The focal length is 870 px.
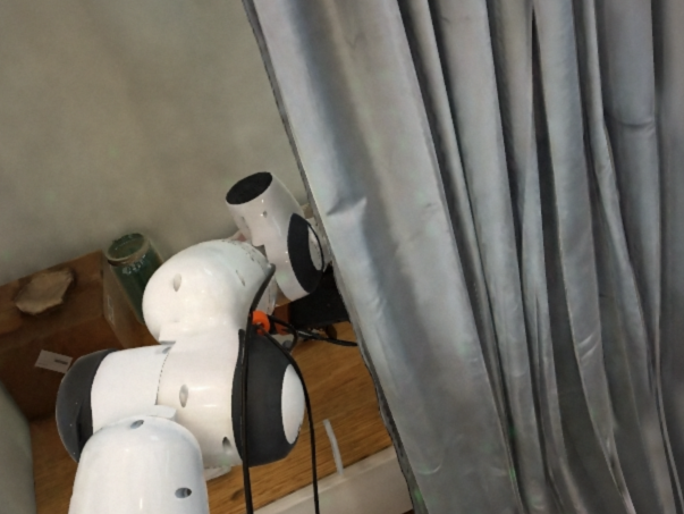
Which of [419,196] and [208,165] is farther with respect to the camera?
[208,165]

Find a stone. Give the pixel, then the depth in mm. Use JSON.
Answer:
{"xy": [48, 288], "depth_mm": 1541}

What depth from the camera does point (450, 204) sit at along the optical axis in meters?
0.815

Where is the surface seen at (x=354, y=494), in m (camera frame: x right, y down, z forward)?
(0.019, 0.359, 1.312)

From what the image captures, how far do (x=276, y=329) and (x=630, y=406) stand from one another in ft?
1.569

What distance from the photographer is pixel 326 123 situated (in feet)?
2.401

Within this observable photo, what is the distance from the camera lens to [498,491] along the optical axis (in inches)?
41.30

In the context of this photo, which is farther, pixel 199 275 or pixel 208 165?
pixel 208 165

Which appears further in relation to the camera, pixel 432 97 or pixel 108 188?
pixel 108 188

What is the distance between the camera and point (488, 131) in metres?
0.756

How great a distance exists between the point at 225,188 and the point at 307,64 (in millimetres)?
1010

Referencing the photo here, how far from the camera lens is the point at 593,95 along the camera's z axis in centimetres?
78.9

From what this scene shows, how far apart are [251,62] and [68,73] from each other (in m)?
0.319

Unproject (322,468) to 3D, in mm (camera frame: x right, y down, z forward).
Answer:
(-29, 319, 1307)

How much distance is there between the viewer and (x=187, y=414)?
71.1 centimetres

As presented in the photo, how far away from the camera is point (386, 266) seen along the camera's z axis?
0.831 meters

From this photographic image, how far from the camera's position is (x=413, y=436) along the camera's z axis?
0.944 metres

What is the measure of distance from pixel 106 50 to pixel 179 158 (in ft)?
0.802
